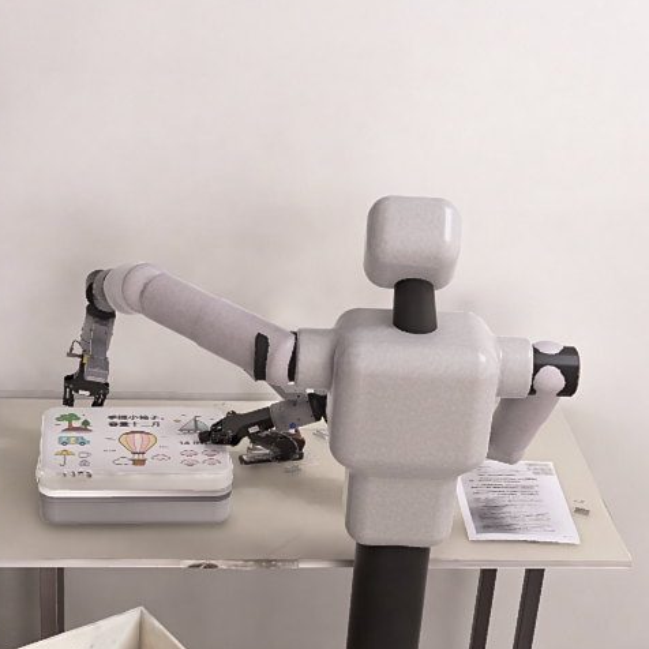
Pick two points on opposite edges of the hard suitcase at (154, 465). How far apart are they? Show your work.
True size ≈ 35.9 cm
Edges: (37, 465), (233, 465)
Size in the image = 233 − 37 = 196 px
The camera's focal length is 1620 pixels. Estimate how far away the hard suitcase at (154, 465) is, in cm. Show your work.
Distance from the camera = focal length × true size ÷ size in the image = 1620 × 35.9 ÷ 196 = 296.7 cm
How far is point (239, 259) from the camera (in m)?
3.273
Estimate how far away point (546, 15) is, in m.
3.056
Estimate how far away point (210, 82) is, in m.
3.082
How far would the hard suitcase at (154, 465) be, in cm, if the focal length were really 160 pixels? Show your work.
Distance from the camera = focal length × true size ÷ size in the image = 160 × 35.9 ÷ 196 = 29.3 cm
